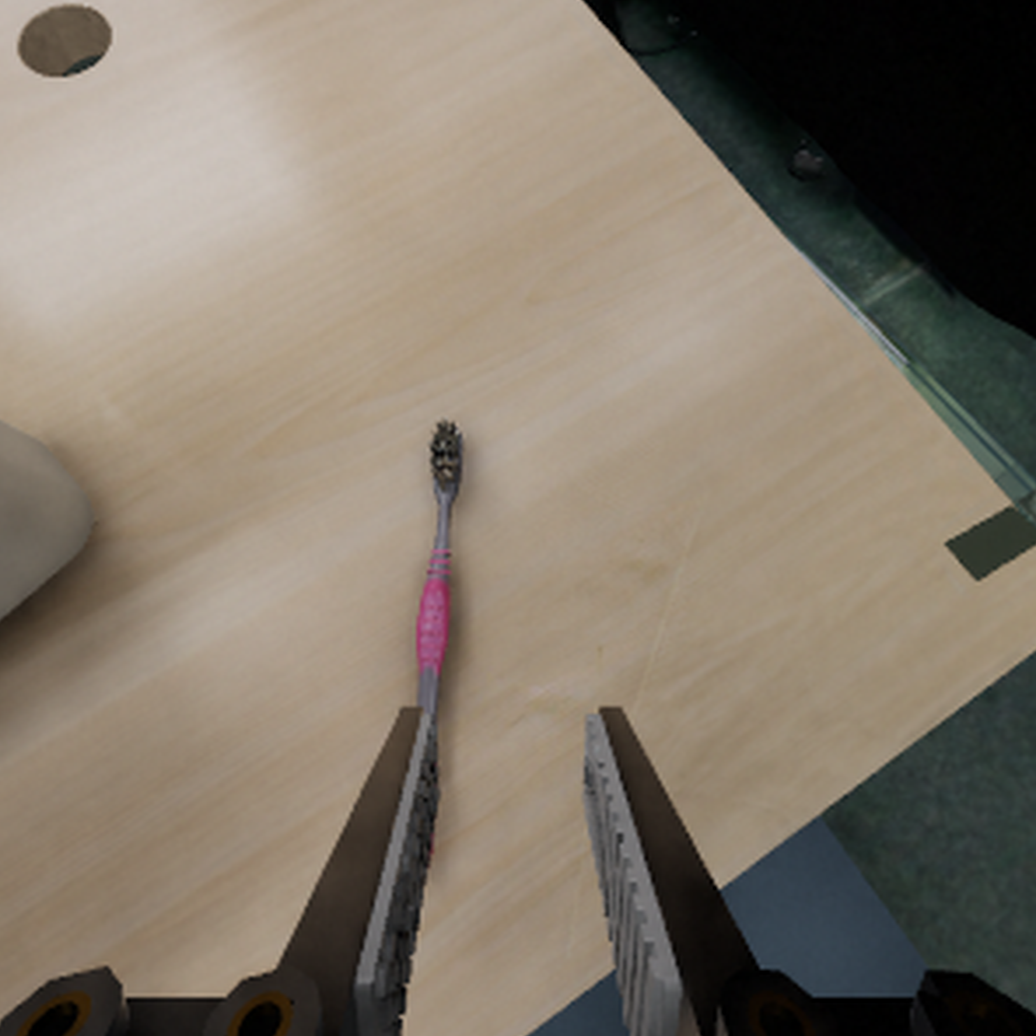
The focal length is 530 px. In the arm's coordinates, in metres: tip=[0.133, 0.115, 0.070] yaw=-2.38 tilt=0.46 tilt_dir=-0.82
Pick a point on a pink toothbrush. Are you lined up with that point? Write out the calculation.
Pink toothbrush: pixel (428, 621)
Spot straight below the gripper: (505, 704)
Error right in the image ≈ -0.031 m
Error up in the image ≈ 0.033 m
Image right, in the arm's axes = (cos(yaw), sin(yaw)) = (cos(-2.38), sin(-2.38)) = (-0.724, -0.690)
Image up, in the arm's axes = (-sin(yaw), cos(yaw)) = (0.690, -0.724)
Move = error right * image right + error up * image up = -0.031 * (-0.724, -0.690) + 0.033 * (0.690, -0.724) = (0.045, -0.003) m
Target = tip + move = (0.133, 0.115) + (0.045, -0.003) = (0.178, 0.112) m
Length of the move = sqrt(0.045^2 + (-0.003)^2) = 0.045 m
Lined up (within 0.02 m)? 0.045 >= 0.02, so no
